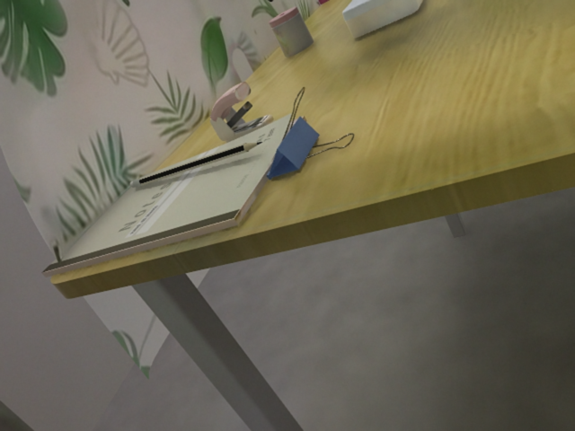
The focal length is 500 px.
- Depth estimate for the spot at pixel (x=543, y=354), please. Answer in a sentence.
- From the lens, the spot at pixel (x=543, y=354) is about 1000 mm away.
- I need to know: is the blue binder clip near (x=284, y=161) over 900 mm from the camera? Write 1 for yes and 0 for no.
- 0
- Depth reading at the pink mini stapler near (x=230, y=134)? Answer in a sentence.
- As far as I can tell, the pink mini stapler near (x=230, y=134) is 505 mm from the camera.
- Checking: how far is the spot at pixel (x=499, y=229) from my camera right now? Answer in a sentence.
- Measured from the camera, the spot at pixel (x=499, y=229) is 1368 mm away.
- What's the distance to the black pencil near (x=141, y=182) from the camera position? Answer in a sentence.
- From the lens, the black pencil near (x=141, y=182) is about 508 mm away.
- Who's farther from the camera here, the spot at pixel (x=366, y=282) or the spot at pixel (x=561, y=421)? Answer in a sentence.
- Between the spot at pixel (x=366, y=282) and the spot at pixel (x=561, y=421), the greater distance from the camera belongs to the spot at pixel (x=366, y=282).
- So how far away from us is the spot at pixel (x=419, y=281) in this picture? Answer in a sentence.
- The z-distance from the camera to the spot at pixel (x=419, y=281) is 1353 mm.
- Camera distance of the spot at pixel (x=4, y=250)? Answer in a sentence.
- From the lens, the spot at pixel (x=4, y=250) is about 1426 mm away.
